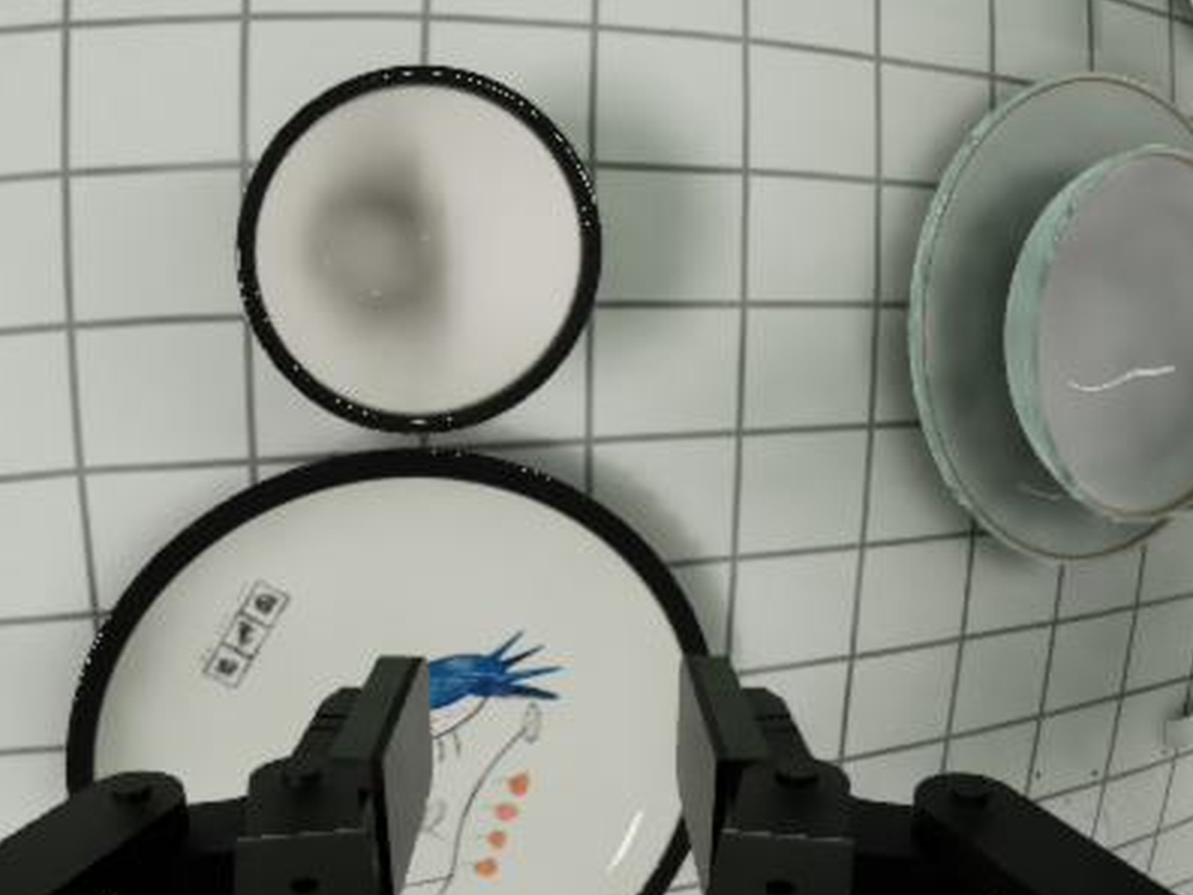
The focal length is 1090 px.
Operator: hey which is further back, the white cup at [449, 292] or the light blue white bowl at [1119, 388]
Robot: The light blue white bowl is farther.
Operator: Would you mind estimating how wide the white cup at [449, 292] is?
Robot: roughly 2.9 inches
